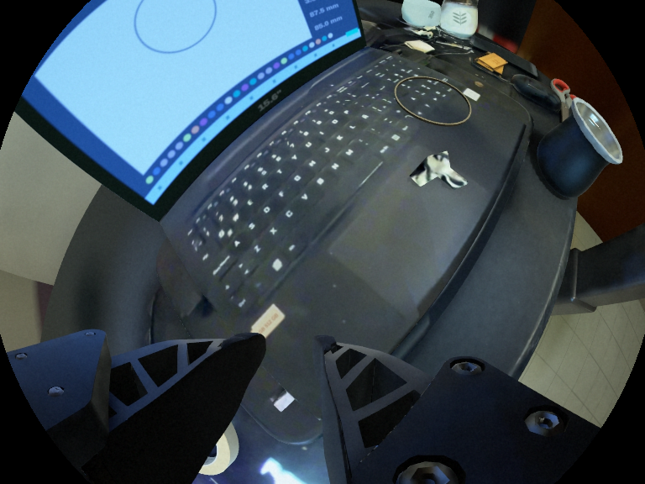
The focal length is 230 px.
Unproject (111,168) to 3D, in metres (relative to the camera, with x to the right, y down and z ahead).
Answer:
(-0.188, -0.065, 0.137)

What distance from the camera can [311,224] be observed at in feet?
0.57

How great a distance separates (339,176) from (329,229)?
4.8 cm

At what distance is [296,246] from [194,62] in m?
0.19

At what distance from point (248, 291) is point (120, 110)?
19.0 cm

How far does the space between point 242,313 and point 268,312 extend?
0.02m

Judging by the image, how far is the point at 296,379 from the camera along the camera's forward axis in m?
0.14

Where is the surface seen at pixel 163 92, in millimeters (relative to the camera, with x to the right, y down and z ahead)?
(-137, -129, 136)

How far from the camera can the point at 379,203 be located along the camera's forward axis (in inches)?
6.73

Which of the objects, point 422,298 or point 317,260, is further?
point 317,260

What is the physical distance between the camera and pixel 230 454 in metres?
0.13

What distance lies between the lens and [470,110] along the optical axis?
0.18m

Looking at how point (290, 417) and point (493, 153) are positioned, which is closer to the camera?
point (290, 417)

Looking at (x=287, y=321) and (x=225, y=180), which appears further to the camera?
(x=225, y=180)

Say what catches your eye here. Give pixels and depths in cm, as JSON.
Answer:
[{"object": "black cup", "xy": [568, 161], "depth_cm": 12.8}, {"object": "white round container", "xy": [426, 13], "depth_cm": 25.7}, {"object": "black mouse", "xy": [529, 85], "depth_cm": 19.3}, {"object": "black phone", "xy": [492, 48], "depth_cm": 25.2}]

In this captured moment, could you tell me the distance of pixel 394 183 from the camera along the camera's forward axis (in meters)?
0.17

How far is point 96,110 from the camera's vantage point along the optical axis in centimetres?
9.8

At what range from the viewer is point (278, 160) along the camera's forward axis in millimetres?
200
